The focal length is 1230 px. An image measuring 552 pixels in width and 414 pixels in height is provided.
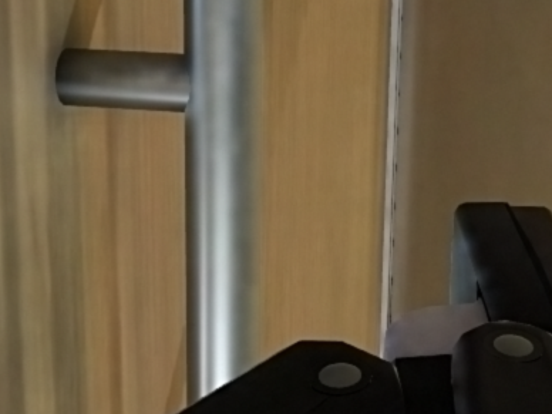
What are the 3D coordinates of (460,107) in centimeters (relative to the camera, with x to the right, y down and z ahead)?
(6.6, -3.6, 44.1)

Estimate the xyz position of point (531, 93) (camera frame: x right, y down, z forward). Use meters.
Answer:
(0.074, -0.033, 0.353)

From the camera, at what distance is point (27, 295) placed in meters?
0.188

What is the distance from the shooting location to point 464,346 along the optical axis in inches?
4.87

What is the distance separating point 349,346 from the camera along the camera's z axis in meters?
0.123

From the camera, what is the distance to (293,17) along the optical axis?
0.353 m

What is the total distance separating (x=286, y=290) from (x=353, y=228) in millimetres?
117

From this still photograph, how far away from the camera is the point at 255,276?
0.195m

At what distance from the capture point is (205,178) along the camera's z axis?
0.189 meters

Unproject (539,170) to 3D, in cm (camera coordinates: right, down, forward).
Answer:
(7.4, -1.0, 34.5)

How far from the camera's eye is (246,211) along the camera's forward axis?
0.191 m

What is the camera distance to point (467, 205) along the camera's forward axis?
162mm

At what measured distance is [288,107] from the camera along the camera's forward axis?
35.3cm
